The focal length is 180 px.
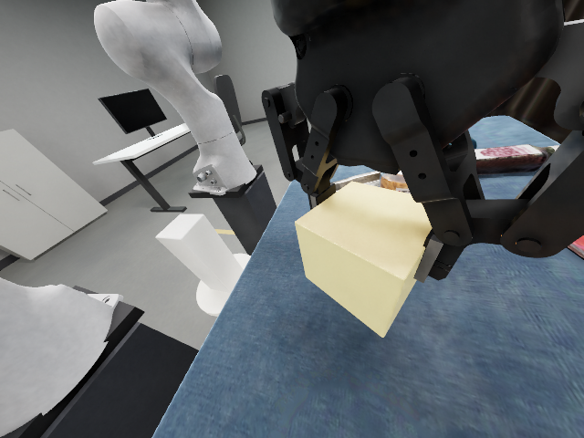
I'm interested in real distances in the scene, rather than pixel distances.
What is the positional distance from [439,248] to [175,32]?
0.54m

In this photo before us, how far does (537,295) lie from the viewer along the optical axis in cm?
19.4

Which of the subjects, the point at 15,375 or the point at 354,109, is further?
the point at 15,375

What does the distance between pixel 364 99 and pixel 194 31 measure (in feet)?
1.68

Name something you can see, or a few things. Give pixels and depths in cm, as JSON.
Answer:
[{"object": "yellow cube", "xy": [358, 240], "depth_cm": 9.7}]

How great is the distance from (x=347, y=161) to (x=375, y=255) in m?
0.05

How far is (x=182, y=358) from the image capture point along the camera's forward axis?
1.156 ft

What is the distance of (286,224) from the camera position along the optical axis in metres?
0.38

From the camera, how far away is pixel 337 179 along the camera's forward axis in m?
0.47

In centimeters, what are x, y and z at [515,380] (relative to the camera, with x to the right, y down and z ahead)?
(19.6, 14.2, 15.4)

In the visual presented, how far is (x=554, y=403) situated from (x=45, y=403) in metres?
0.51

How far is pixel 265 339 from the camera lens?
223 mm

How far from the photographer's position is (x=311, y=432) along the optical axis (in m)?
0.16

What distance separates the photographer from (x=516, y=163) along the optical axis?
322 millimetres

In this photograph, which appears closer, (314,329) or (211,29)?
(314,329)

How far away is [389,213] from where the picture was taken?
0.11 meters

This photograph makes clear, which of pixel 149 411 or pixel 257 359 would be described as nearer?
pixel 257 359

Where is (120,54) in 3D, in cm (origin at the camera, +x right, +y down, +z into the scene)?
(-29.6, -28.5, 30.3)
